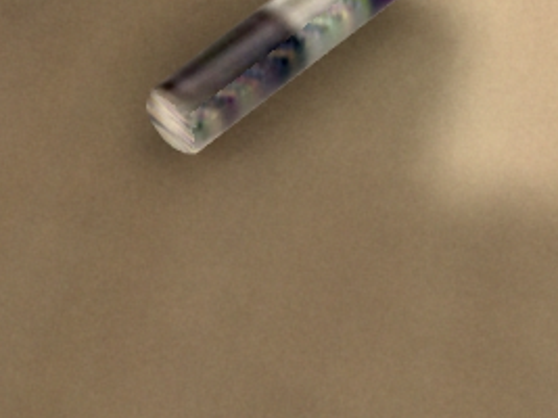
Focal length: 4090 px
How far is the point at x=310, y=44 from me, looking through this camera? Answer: From where the picture was taken, the point at x=310, y=44 is about 0.547 metres away.
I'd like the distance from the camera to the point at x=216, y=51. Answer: From the viewpoint of this photo, the point at x=216, y=51 is 0.543 metres away.
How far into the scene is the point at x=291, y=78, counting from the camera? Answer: The point at x=291, y=78 has a depth from the camera of 0.548 metres.
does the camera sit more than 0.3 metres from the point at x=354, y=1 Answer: Yes
